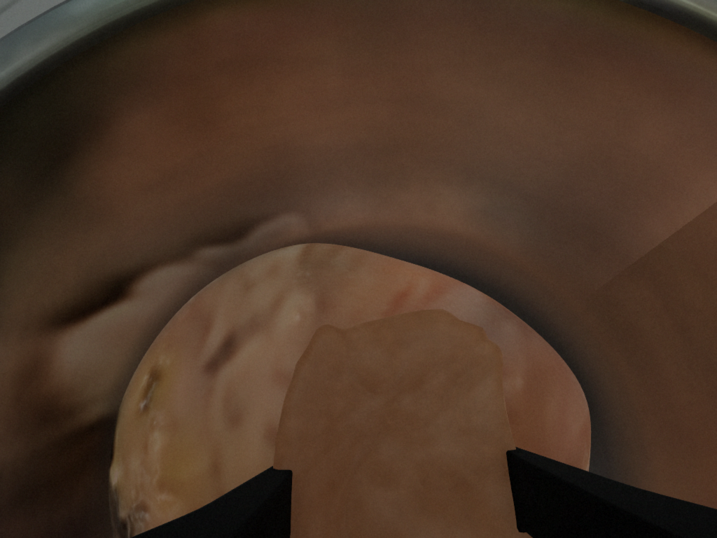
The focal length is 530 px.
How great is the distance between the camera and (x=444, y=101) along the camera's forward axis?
10.9 centimetres

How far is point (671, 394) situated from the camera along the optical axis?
11.7 cm

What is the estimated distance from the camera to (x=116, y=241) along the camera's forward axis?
0.344ft

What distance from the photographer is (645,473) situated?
0.122 metres

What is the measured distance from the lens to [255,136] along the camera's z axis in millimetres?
110

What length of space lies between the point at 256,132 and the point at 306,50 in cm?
2.0

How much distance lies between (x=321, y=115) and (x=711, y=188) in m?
0.076

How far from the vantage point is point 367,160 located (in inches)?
4.82

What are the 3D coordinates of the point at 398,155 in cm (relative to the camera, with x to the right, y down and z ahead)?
(0.9, -2.6, 12.1)

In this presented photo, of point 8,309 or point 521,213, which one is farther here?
point 521,213

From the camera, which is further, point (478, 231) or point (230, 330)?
point (478, 231)

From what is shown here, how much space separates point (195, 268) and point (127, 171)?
1.27 inches

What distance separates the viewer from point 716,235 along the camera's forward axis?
0.325 ft

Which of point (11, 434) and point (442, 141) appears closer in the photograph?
point (11, 434)

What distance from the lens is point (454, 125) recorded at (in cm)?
11.3

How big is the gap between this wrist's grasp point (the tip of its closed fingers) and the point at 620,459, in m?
0.066

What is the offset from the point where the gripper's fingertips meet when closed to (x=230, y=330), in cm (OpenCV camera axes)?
(-3.4, -2.5, 2.2)

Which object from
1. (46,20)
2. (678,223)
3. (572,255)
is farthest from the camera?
(572,255)

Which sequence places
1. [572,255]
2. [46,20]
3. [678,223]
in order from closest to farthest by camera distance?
[46,20], [678,223], [572,255]

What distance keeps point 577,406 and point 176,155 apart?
9.9 centimetres

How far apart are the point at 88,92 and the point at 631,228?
0.351 feet

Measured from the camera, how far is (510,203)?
0.125 meters

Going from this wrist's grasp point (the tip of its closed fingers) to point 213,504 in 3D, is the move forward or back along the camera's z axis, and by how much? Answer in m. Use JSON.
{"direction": "back", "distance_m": 0.031}

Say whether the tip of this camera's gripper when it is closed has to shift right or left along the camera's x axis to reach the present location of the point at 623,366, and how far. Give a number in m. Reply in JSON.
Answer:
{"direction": "right", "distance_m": 0.057}

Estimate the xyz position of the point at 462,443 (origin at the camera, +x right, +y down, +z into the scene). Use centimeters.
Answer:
(1.6, 2.7, 8.3)

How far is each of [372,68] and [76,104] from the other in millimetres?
53

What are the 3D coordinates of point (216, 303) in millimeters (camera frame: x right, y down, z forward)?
(-32, 8, 120)
